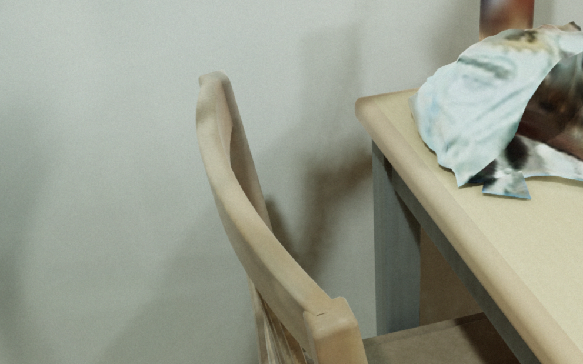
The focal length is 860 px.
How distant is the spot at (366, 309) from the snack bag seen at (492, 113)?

596 mm.

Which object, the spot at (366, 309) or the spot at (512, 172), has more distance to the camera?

The spot at (366, 309).

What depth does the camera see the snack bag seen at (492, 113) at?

912 mm.

